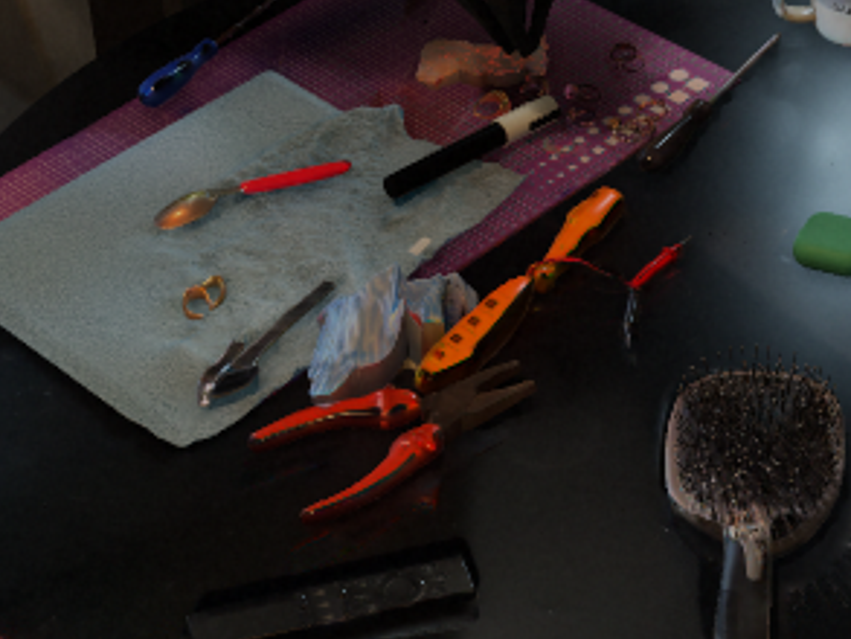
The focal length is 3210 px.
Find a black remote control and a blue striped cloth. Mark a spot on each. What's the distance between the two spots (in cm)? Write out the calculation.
Black remote control: at (239, 620), depth ≈ 180.2 cm
Blue striped cloth: at (376, 320), depth ≈ 196.1 cm
Offset in the image plane ≈ 17.8 cm
Depth offset = 196.1 - 180.2 = 15.9 cm
Distance = √(offset in the image plane² + depth offset²) = √(17.8² + 15.9²) = 23.9 cm
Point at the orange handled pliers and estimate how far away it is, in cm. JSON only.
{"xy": [384, 408], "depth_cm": 192.6}
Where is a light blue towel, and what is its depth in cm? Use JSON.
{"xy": [82, 297], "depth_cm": 204.4}
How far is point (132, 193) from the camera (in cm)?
212.8
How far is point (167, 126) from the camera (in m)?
2.20
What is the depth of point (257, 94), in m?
2.21
